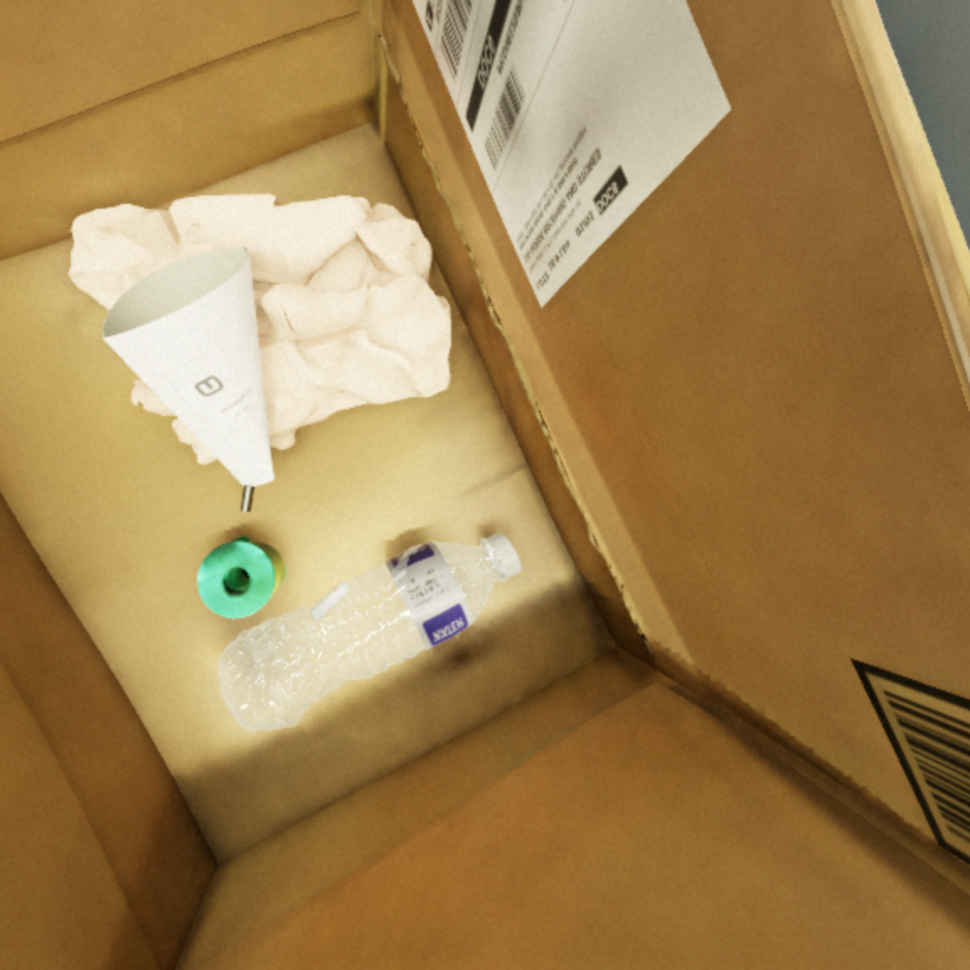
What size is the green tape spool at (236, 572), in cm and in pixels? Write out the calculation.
Actual size ≈ 4.8 cm
Endpoints: (213, 550), (266, 602)
Size in pixels = √((266 − 213)² + (602 − 550)²) = 74 px
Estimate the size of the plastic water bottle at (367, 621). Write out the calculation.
Actual size ≈ 19.2 cm
Endpoints: (225, 703), (495, 550)
Size in pixels = √((495 − 225)² + (703 − 550)²) = 310 px
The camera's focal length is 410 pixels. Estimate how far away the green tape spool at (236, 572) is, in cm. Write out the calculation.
Depth = focal length × actual size ÷ size in pixels = 410 × 4.8 ÷ 74 = 26.6 cm
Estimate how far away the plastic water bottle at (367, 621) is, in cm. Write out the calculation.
Depth = focal length × actual size ÷ size in pixels = 410 × 19.2 ÷ 310 = 25.4 cm
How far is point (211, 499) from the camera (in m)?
0.30
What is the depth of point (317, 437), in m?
0.31
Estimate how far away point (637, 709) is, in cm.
25.7
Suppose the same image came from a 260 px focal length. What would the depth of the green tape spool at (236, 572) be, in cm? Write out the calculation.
Depth = focal length × actual size ÷ size in pixels = 260 × 4.8 ÷ 74 = 16.9 cm
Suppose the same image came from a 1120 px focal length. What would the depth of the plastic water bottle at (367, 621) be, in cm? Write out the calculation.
Depth = focal length × actual size ÷ size in pixels = 1120 × 19.2 ÷ 310 = 69.4 cm
